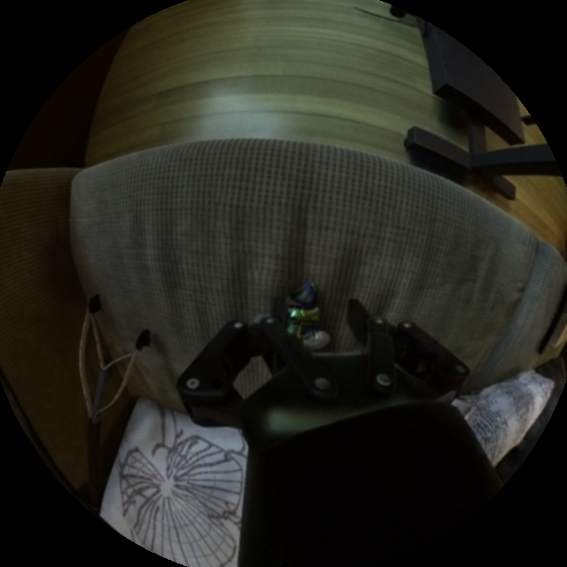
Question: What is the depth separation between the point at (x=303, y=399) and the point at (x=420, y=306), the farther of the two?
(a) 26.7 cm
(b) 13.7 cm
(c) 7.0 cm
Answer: (b) 13.7 cm

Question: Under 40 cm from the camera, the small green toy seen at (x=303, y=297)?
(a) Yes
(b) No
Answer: (a) Yes

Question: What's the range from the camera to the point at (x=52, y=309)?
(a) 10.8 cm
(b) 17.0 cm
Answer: (b) 17.0 cm

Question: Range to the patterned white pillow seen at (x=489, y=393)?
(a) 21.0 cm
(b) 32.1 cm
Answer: (a) 21.0 cm

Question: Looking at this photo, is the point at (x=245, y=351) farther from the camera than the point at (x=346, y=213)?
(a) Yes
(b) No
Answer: (b) No

